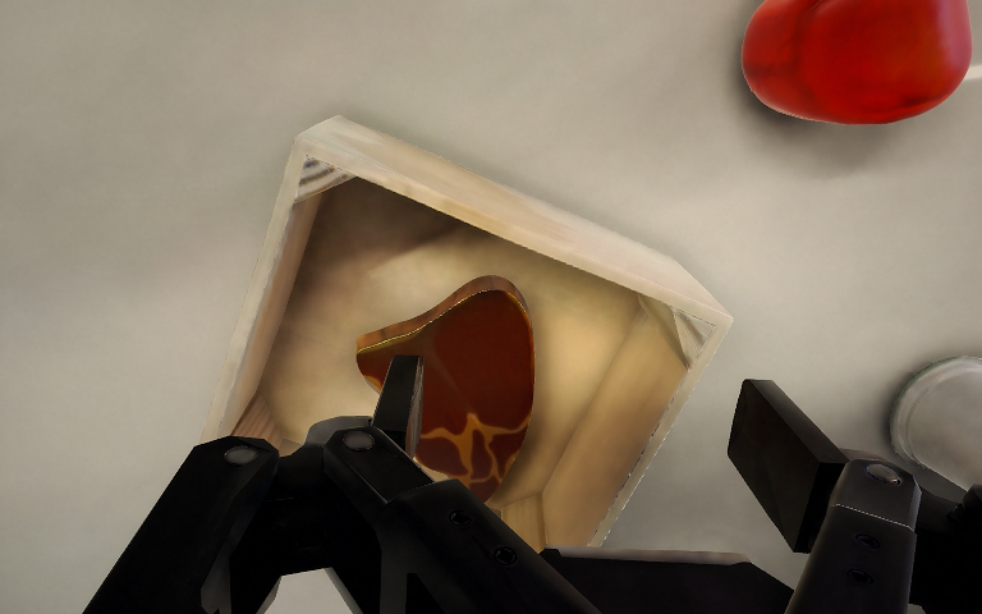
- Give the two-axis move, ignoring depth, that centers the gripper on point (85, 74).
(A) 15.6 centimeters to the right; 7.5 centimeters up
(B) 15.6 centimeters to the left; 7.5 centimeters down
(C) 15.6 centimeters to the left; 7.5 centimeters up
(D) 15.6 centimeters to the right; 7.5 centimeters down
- (C)
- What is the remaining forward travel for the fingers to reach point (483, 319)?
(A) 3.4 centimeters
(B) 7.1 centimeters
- (B)
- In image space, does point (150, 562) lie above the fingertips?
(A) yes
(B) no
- (B)
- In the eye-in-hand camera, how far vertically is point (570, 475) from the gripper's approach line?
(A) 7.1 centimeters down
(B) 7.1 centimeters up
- (A)
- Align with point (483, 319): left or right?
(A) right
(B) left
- (B)
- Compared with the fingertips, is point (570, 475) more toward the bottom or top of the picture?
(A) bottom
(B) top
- (A)
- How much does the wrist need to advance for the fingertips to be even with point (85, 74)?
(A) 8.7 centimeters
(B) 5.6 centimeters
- (A)
